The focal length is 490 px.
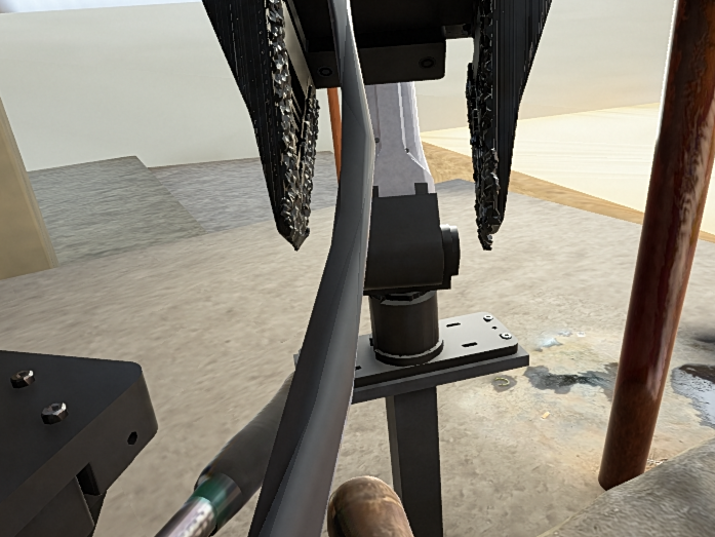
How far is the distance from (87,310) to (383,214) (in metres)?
1.197

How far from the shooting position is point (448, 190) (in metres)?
2.067

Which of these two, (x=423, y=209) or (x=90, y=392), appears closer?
(x=90, y=392)

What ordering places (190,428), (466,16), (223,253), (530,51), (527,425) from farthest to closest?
(223,253)
(190,428)
(527,425)
(466,16)
(530,51)

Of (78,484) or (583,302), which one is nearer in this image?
(78,484)

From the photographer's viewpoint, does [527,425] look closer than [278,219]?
No

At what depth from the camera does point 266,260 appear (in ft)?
4.965

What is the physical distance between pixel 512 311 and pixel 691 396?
369 mm

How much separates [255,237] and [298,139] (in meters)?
1.616

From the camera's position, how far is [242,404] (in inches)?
33.55

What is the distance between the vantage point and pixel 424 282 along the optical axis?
15.26 inches

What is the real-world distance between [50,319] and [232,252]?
0.540 metres

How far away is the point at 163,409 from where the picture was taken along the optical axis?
0.870m

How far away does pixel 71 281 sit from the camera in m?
1.531

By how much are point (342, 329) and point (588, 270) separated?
49.30 inches

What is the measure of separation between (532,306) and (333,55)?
0.957 metres

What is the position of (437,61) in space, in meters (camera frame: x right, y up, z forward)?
(0.029, 0.076, 0.176)

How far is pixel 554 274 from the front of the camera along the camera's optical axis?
1173mm

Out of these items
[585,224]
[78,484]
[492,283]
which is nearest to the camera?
[78,484]

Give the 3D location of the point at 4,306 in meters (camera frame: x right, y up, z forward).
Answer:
(-0.988, -0.106, 1.405)

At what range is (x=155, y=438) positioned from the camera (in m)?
0.798

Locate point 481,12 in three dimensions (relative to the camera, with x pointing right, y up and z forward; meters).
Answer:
(0.033, 0.068, 0.127)

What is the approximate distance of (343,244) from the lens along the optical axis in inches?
2.62
